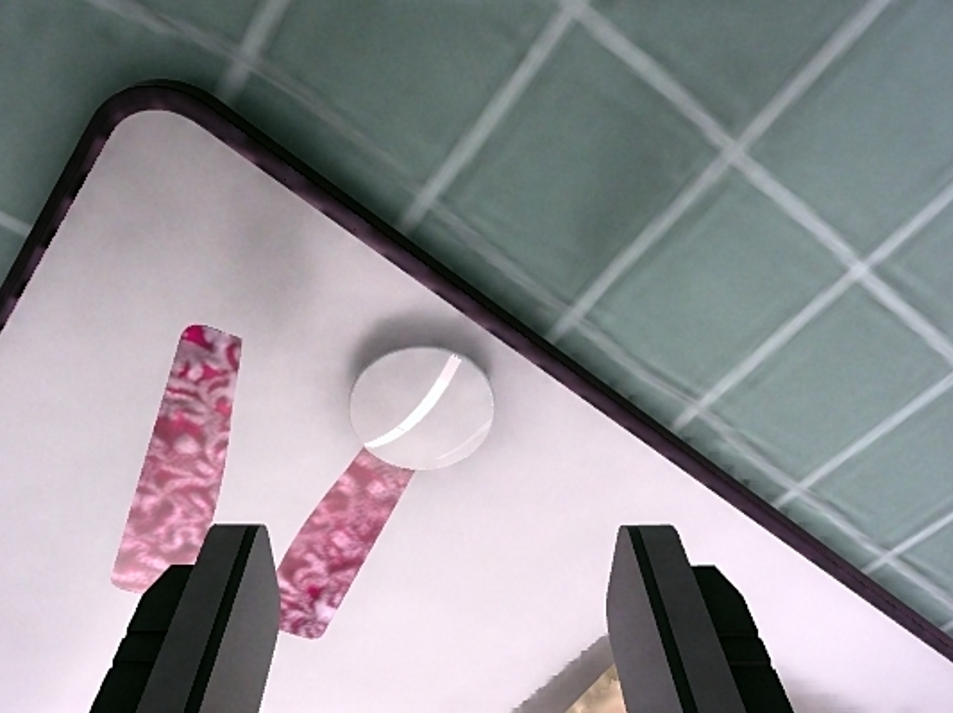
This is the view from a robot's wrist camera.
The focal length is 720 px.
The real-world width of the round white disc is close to 1.1 inches.
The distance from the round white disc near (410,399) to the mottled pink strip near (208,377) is 1.7 inches.
